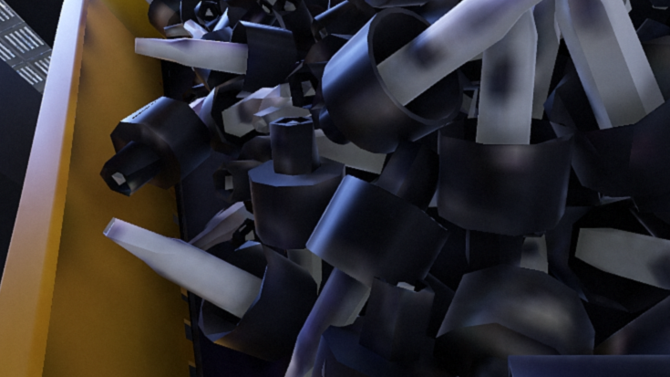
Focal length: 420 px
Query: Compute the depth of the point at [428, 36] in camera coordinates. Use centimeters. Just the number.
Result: 8.9
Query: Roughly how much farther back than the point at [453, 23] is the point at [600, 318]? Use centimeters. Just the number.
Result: 2.9
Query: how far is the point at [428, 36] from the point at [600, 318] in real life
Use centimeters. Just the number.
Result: 8.9
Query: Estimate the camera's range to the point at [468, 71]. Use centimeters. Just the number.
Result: 14.0
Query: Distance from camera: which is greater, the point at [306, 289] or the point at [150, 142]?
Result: point at [150, 142]
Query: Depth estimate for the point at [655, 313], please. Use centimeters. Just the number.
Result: 7.5
